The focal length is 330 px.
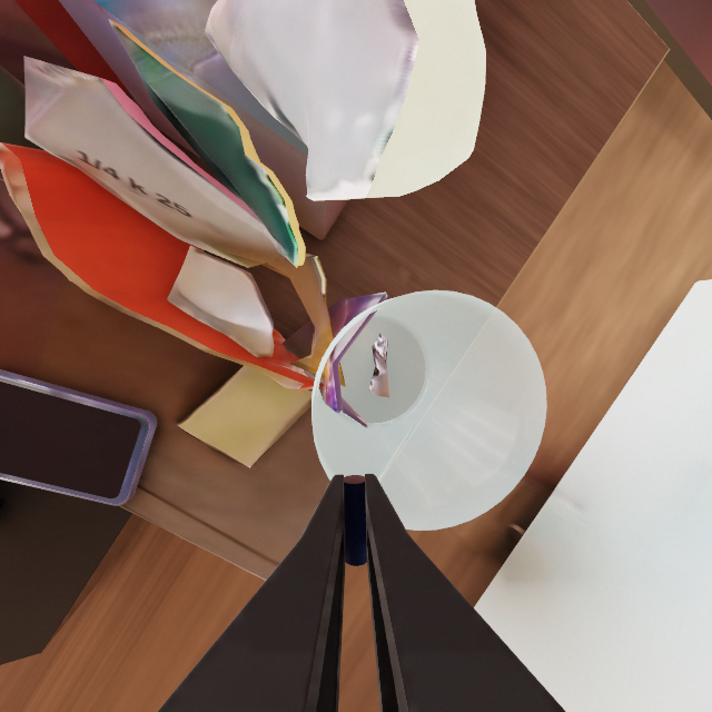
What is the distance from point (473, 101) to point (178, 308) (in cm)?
18.9

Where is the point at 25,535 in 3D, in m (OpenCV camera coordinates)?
(-0.712, 0.387, 0.715)

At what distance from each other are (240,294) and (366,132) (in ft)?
0.411

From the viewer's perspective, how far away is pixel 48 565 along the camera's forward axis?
72.8 centimetres

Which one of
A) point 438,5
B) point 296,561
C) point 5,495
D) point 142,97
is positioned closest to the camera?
point 296,561

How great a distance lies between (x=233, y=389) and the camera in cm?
27.9

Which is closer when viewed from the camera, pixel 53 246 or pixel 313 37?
pixel 313 37

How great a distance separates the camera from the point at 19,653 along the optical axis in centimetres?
73.6

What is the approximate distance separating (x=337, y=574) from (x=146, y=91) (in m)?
0.266

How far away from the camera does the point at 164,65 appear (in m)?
0.130

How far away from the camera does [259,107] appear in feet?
0.488

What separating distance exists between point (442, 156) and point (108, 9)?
155 mm

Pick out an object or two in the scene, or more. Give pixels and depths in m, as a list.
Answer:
- black smartphone (52, 436): 0.254 m
- crumpled foil wrapper (379, 384): 0.286 m
- opened packet (162, 224): 0.200 m

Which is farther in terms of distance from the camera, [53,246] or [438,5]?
[53,246]

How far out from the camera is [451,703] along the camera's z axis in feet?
0.127

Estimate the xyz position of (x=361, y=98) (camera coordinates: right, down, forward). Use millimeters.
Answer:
(2, -78, 101)

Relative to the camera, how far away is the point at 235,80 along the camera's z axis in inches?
5.76

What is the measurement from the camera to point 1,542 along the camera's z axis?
2.328 ft
